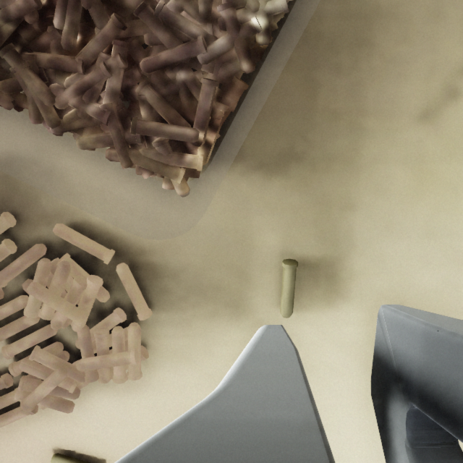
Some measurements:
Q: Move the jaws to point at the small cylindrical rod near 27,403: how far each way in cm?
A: left 4.6, down 1.3
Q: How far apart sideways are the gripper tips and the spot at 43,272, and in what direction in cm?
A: left 4.2
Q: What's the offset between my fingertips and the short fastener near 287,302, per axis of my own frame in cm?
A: left 0.5, up 0.3, forward 1.1
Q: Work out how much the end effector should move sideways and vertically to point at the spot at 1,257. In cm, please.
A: left 4.9, up 1.1
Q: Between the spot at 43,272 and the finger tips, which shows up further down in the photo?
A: the finger tips
